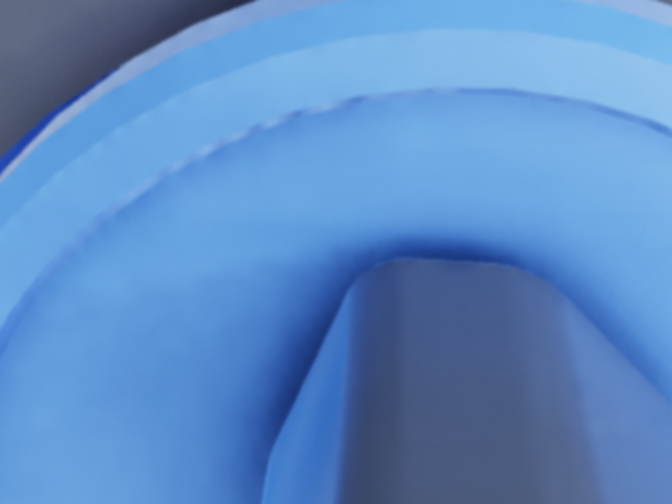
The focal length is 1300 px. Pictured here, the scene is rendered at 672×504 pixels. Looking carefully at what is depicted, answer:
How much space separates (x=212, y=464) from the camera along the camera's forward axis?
4.40 inches

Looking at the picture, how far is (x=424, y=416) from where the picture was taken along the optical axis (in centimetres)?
8.0

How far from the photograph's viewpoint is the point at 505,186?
0.098 metres

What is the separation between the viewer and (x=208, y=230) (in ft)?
0.332

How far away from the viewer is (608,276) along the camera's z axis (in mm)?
101

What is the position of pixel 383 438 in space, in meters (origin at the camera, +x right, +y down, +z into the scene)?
(0.003, 0.011, 0.079)

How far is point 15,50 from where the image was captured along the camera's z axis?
128 mm

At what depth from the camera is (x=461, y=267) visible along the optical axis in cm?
9.6

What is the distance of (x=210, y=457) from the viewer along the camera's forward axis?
111 mm

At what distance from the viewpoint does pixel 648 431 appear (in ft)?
0.304

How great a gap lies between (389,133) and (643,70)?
0.019 metres

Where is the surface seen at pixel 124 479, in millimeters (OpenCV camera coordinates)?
(-17, 19, 113)

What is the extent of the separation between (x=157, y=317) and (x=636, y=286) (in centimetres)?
3.8

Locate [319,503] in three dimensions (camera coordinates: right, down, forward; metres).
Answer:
(-0.001, 0.015, 0.081)
